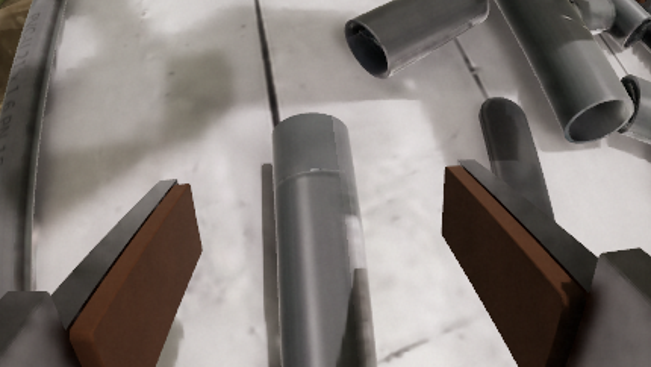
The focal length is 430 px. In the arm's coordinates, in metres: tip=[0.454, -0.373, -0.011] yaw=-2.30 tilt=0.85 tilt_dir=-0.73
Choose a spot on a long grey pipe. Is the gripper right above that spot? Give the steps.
Long grey pipe: pixel (3, 266)
Where the gripper would land: (322, 263)
Gap right in the image ≈ -0.112 m
Gap up in the image ≈ 0.006 m
Image right, in the arm's axes = (cos(yaw), sin(yaw)) = (cos(-2.30), sin(-2.30)) = (-0.666, -0.746)
Image up, in the arm's axes = (-sin(yaw), cos(yaw)) = (0.746, -0.666)
Move = gap right × image right + gap up × image up = -0.112 × (-0.666, -0.746) + 0.006 × (0.746, -0.666) = (0.079, 0.080) m
Target = tip + move = (0.454, -0.373) + (0.079, 0.080) = (0.533, -0.293) m
Length of the move = √(0.079² + 0.080²) = 0.112 m
Lined up (within 0.02 m)? 0.112 ≥ 0.02, so no
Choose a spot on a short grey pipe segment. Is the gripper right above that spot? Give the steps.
Short grey pipe segment: pixel (464, 5)
Where the gripper would land: (322, 263)
Gap right in the image ≈ 0.068 m
Gap up in the image ≈ 0.112 m
Image right, in the arm's axes = (cos(yaw), sin(yaw)) = (cos(-2.30), sin(-2.30)) = (-0.666, -0.746)
Image up, in the arm's axes = (-sin(yaw), cos(yaw)) = (0.746, -0.666)
Move = gap right × image right + gap up × image up = 0.068 × (-0.666, -0.746) + 0.112 × (0.746, -0.666) = (0.038, -0.125) m
Target = tip + move = (0.454, -0.373) + (0.038, -0.125) = (0.492, -0.498) m
Length of the move = √(0.038² + (-0.125)²) = 0.131 m
Lined up (within 0.02 m)? 0.131 ≥ 0.02, so no
